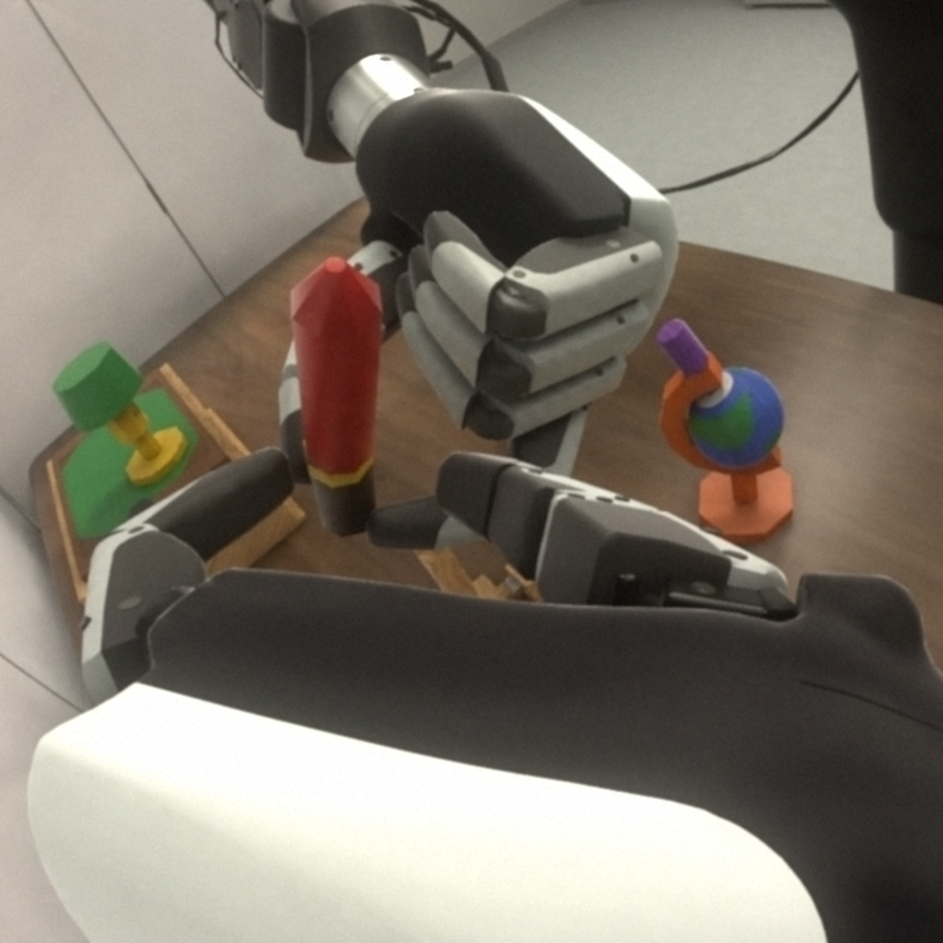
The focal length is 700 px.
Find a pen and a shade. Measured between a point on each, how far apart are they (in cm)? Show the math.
Pen: pixel (340, 374), depth ≈ 13.3 cm
Shade: pixel (114, 377), depth ≈ 43.9 cm
Difference across the image ≈ 16.7 cm
Depth difference = 43.9 − 13.3 = 30.6 cm
Straight-line distance = √(difference across the image² + depth difference²) = √(16.7² + 30.6²) = 34.9 cm
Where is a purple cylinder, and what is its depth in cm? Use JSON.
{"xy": [689, 356], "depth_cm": 27.8}
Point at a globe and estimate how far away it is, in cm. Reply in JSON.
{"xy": [752, 407], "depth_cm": 27.7}
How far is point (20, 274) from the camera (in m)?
0.75
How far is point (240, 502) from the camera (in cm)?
15.4
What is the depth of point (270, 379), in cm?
67.5
